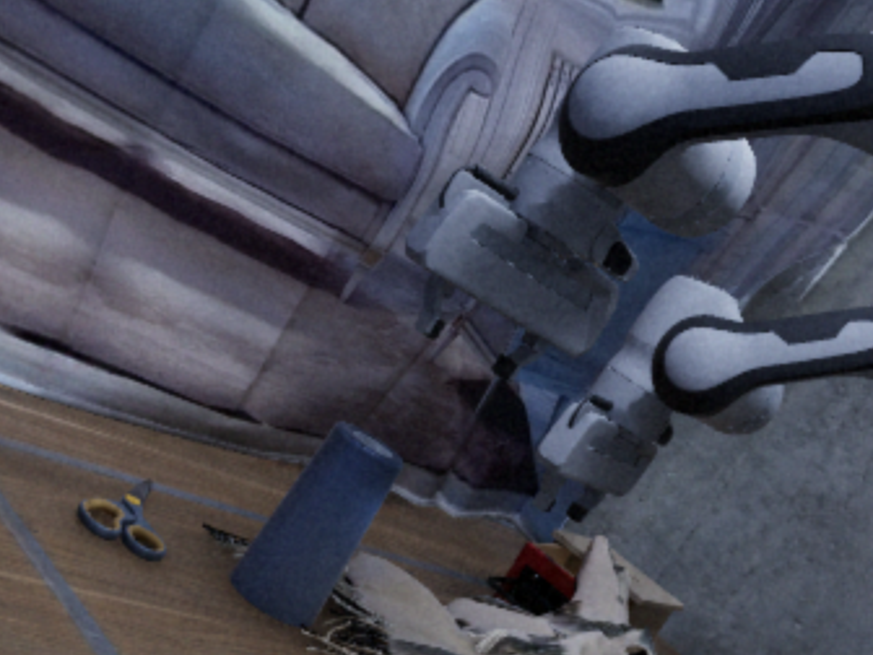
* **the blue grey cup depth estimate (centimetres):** 125
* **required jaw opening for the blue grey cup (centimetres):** 8
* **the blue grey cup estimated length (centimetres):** 18
